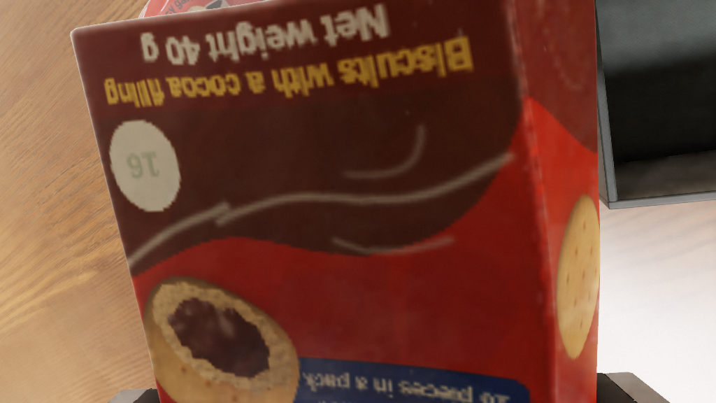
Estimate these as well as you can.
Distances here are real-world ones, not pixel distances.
Checking: how far is the spot at pixel x=535, y=177 from the spot at pixel x=680, y=327? It's about 236 millimeters.
The spot at pixel x=109, y=232 is how far from the spot at pixel x=105, y=362? About 116 millimeters.
Say how much deeper the spot at pixel x=9, y=255 sits than the spot at pixel x=657, y=241. 160 millimeters farther.
Measure the straight-line distance from the spot at pixel x=657, y=241 to the spot at pixel x=132, y=268. 235 millimeters or so.
Range to the spot at pixel x=535, y=177? Maybe 43 millimeters.
Depth check: which is nearer the camera, the spot at pixel x=109, y=232 or the spot at pixel x=680, y=327? The spot at pixel x=680, y=327 is nearer.
Of the spot at pixel x=105, y=362 and the spot at pixel x=132, y=268, which lies nearer to the camera? The spot at pixel x=132, y=268, I think.
